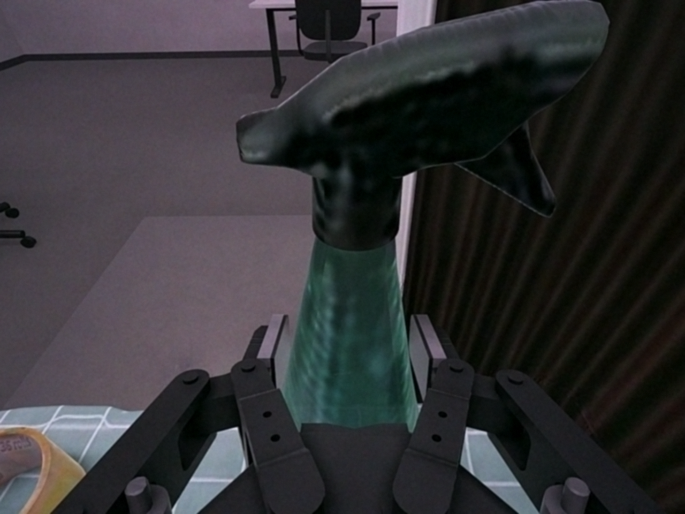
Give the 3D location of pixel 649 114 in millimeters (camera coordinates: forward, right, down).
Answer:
(331, 275, -127)

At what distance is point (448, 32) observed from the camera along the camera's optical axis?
0.081 meters

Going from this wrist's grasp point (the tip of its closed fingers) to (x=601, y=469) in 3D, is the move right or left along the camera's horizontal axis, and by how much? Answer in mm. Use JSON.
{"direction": "right", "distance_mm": 61}

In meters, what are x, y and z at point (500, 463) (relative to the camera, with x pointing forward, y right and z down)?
(0.309, 0.132, 0.173)

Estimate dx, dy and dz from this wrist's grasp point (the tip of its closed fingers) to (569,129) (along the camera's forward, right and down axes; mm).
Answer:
(207, 230, -168)

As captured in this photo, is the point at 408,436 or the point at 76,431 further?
the point at 76,431

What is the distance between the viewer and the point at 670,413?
455mm

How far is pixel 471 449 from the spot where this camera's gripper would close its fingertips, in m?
0.222

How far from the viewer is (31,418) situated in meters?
0.345

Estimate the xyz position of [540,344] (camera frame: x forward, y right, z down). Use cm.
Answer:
(53.7, 28.8, 12.7)

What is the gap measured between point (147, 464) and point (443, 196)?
49.7cm

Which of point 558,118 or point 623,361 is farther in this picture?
point 623,361

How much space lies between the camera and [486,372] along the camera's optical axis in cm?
64.9

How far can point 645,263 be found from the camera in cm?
39.2

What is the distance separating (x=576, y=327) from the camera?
0.486 metres

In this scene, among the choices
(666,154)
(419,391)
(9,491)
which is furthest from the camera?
(419,391)

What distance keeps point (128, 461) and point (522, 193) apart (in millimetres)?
133

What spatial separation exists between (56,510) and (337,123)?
0.108 m

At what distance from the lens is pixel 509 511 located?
0.272 feet

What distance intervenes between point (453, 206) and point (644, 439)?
1.326ft

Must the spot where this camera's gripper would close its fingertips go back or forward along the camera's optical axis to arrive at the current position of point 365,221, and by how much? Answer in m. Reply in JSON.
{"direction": "back", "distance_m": 0.066}

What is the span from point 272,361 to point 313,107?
0.092 meters

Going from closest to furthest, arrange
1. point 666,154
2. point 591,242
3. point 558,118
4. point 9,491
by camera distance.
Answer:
point 9,491 < point 666,154 < point 558,118 < point 591,242

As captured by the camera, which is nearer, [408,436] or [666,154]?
[408,436]

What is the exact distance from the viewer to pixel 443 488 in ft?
0.258

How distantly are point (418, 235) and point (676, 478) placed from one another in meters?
0.474

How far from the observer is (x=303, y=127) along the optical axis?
90mm
